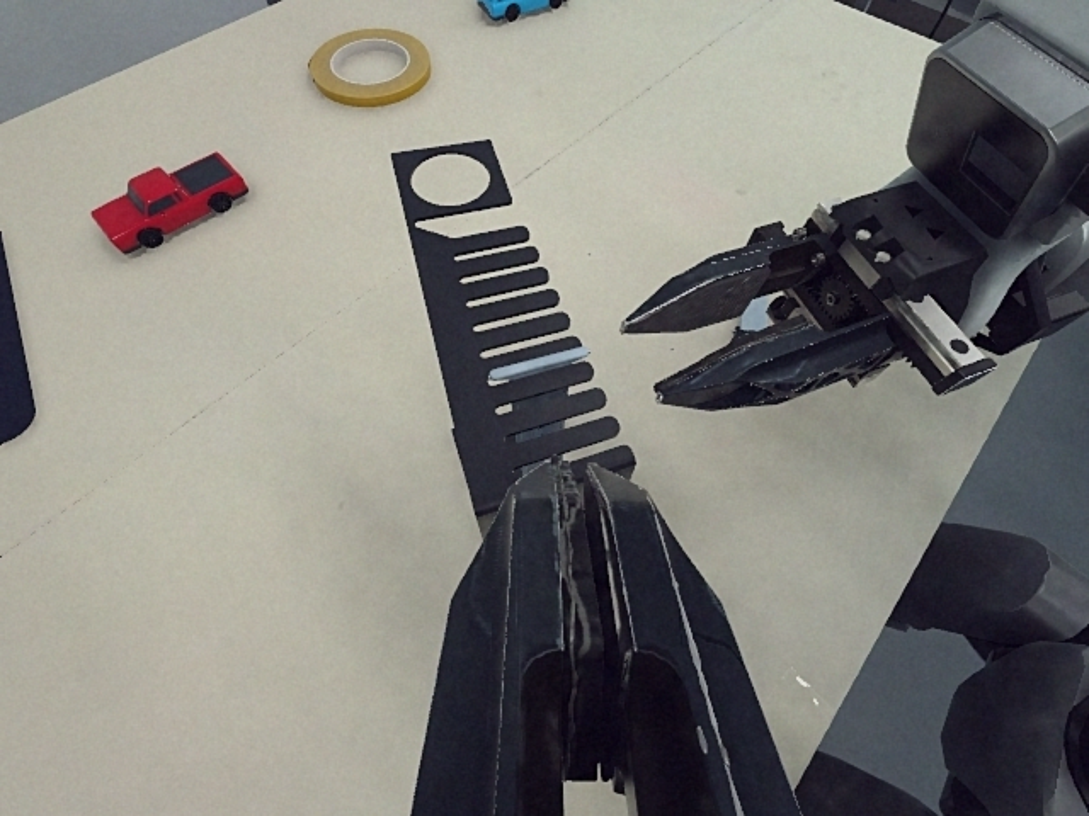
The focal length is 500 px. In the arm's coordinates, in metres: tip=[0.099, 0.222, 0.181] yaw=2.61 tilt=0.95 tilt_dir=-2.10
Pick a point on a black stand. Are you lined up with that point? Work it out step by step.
Black stand: at (473, 437)
Spot straight below the gripper: (548, 582)
Offset right in the image: about -0.026 m
Offset up in the image: about 0.021 m
Image right, in the arm's axes = (cos(yaw), sin(yaw)) = (cos(2.61), sin(2.61)) = (-0.862, 0.507)
Image up, in the arm's axes = (-sin(yaw), cos(yaw)) = (-0.507, -0.862)
Move = offset right * image right + offset up * image up = -0.026 * (-0.862, 0.507) + 0.021 * (-0.507, -0.862) = (0.012, -0.031) m
Goal = tip + move = (0.099, 0.222) + (0.012, -0.031) = (0.111, 0.191) m
Length of the move = sqrt(0.012^2 + (-0.031)^2) = 0.033 m
Lined up (within 0.02 m)? 0.033 >= 0.02, so no
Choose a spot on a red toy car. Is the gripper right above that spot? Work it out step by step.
Red toy car: at (160, 211)
Spot straight below the gripper: (548, 582)
Offset right in the image: about -0.302 m
Offset up in the image: about 0.265 m
Image right, in the arm's axes = (cos(yaw), sin(yaw)) = (cos(2.61), sin(2.61)) = (-0.862, 0.507)
Image up, in the arm's axes = (-sin(yaw), cos(yaw)) = (-0.507, -0.862)
Move = offset right * image right + offset up * image up = -0.302 * (-0.862, 0.507) + 0.265 * (-0.507, -0.862) = (0.126, -0.382) m
Goal = tip + move = (0.099, 0.222) + (0.126, -0.382) = (0.225, -0.160) m
Length of the move = sqrt(0.126^2 + (-0.382)^2) = 0.402 m
Lined up (within 0.02 m)? 0.402 >= 0.02, so no
